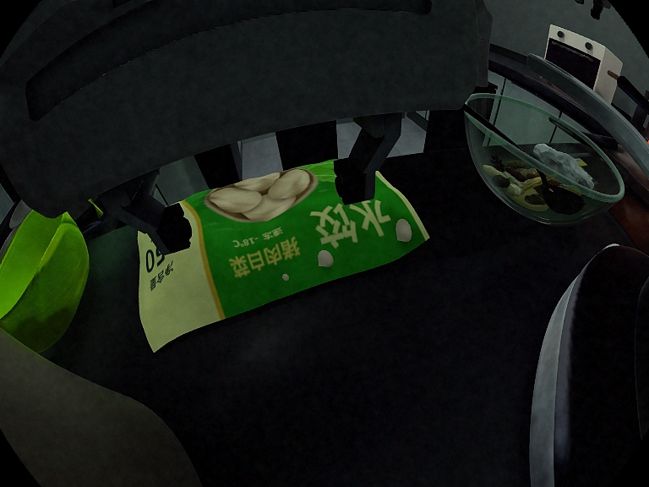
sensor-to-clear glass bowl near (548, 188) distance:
14.2 cm.
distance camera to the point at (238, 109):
6.8 cm.
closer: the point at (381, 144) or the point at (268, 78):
The point at (268, 78).
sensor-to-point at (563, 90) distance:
10.1 cm.
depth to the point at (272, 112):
7.2 cm.
